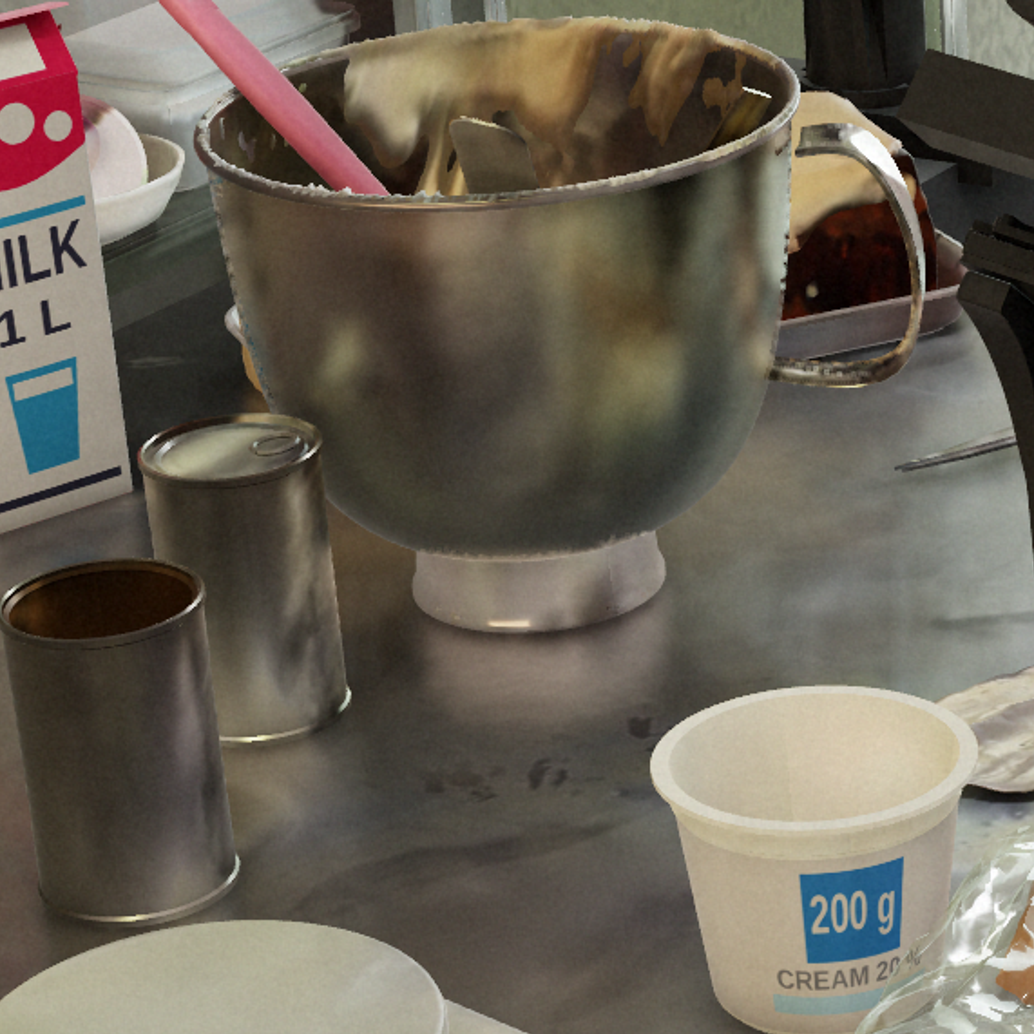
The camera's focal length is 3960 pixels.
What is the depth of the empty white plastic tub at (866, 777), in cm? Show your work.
Physical span ~ 8.3 cm
Edges: (693, 897), (955, 820)
Span in the image = sqrt((955 - 693)**2 + (897 - 820)**2) = 273 px
Distance = focal length * physical span / span in the image = 3960 * 8.3 / 273 = 120.4 cm
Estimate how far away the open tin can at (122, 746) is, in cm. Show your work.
Physical span ~ 12.3 cm
Edges: (93, 559), (150, 925)
Span in the image = sqrt((150 - 93)**2 + (925 - 559)**2) = 370 px
Distance = focal length * physical span / span in the image = 3960 * 12.3 / 370 = 131.6 cm
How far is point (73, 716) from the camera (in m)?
1.26
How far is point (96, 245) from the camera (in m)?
1.60
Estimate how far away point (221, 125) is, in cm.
147.2
